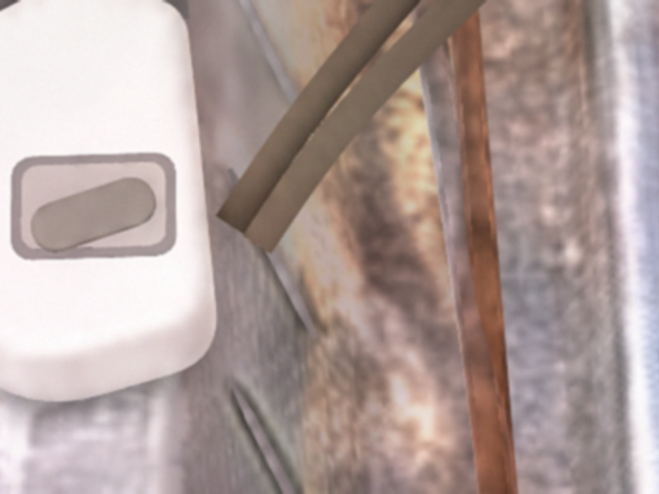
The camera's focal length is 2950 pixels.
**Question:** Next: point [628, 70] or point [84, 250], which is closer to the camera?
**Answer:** Point [84, 250].

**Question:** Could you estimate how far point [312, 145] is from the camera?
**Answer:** 22.1 in.

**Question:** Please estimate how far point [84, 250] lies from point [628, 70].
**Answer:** 5.8 in.

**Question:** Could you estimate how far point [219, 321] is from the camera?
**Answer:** 23.2 in.

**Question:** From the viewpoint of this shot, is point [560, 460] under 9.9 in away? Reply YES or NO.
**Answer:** NO.

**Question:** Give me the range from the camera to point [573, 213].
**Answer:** 25.1 in.

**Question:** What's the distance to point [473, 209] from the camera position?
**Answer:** 22.6 in.

